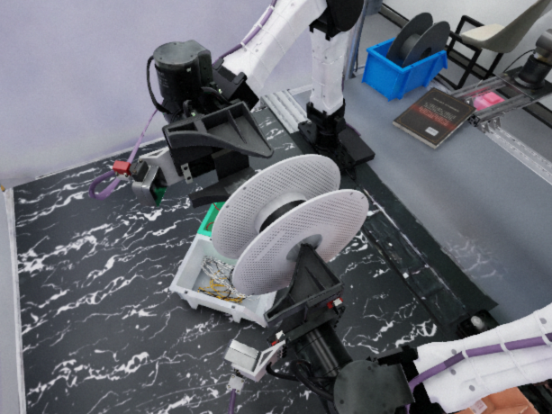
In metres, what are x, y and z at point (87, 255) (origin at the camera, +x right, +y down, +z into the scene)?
(-0.407, 0.104, 0.703)

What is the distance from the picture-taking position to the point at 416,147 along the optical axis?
0.91 m

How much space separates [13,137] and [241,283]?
0.77 metres

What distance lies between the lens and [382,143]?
3.003ft

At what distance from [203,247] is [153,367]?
229 mm

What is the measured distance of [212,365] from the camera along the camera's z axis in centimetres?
57.8

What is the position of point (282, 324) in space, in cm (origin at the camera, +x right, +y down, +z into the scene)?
(0.9, 16.7, 46.4)

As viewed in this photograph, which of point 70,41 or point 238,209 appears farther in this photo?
point 70,41

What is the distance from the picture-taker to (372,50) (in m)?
0.99

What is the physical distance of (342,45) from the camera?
610 millimetres

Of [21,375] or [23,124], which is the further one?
[23,124]

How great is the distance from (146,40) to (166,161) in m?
0.50

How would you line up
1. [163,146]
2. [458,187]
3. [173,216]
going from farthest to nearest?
[163,146], [458,187], [173,216]

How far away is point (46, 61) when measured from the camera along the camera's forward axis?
27.82 inches

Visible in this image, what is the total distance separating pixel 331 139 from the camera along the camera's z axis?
32.56 inches

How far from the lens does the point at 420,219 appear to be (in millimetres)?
766

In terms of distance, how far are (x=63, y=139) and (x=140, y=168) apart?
0.63m
